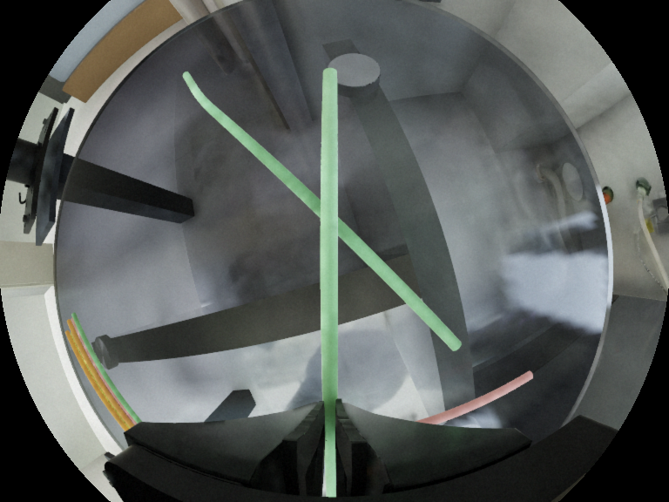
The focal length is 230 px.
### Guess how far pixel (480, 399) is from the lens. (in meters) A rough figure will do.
0.09 m

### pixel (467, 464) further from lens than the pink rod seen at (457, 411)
No

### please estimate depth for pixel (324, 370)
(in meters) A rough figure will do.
0.08 m

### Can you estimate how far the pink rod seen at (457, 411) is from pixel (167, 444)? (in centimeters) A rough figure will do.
13 cm

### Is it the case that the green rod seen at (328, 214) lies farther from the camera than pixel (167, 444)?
Yes

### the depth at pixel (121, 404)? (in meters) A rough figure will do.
0.11 m

